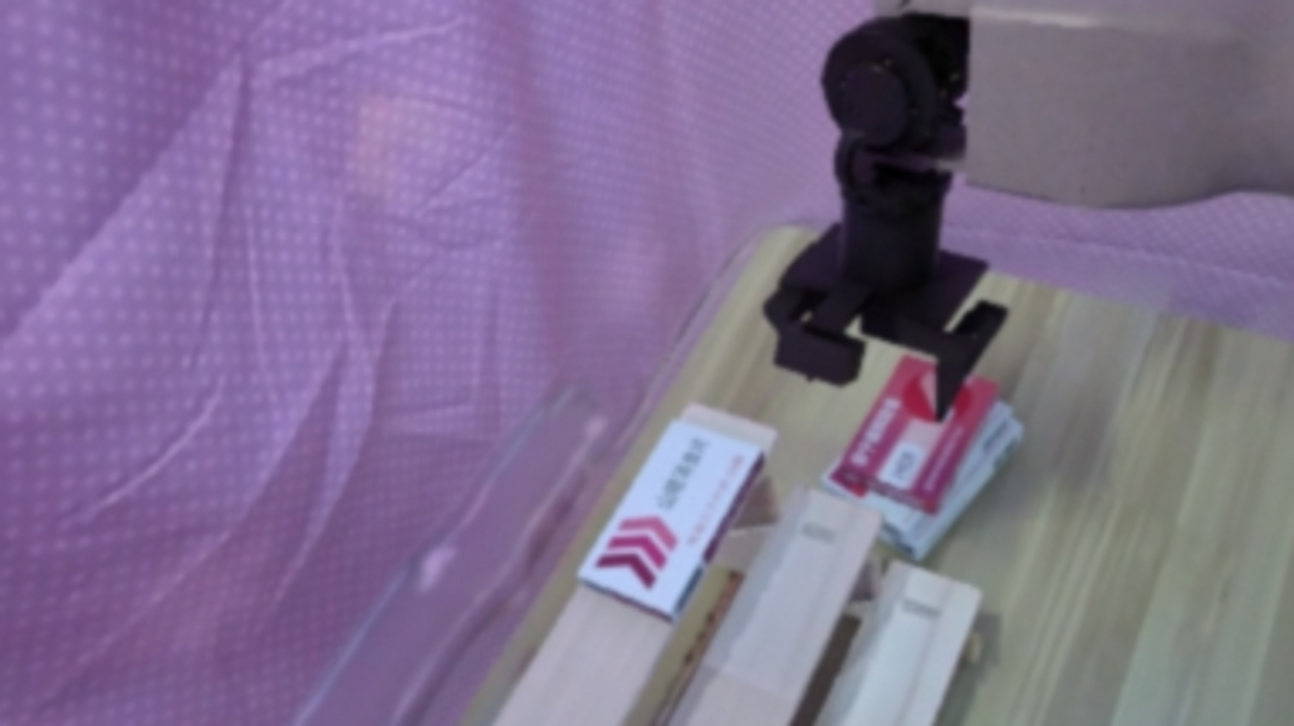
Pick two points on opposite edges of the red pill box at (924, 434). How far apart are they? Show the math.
Actual span ≈ 7.9 cm
Endpoints: (871, 406), (965, 456)
Apparent span = √((965 − 871)² + (456 − 406)²) = 106 px
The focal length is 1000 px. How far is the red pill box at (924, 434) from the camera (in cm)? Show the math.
Depth = focal length × actual span ÷ apparent span = 1000 × 7.9 ÷ 106 = 74.5 cm
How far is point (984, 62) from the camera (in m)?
0.456
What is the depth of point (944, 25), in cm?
49.4
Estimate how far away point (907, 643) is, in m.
0.658
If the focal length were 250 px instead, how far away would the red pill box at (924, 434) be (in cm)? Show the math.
Depth = focal length × actual span ÷ apparent span = 250 × 7.9 ÷ 106 = 18.6 cm
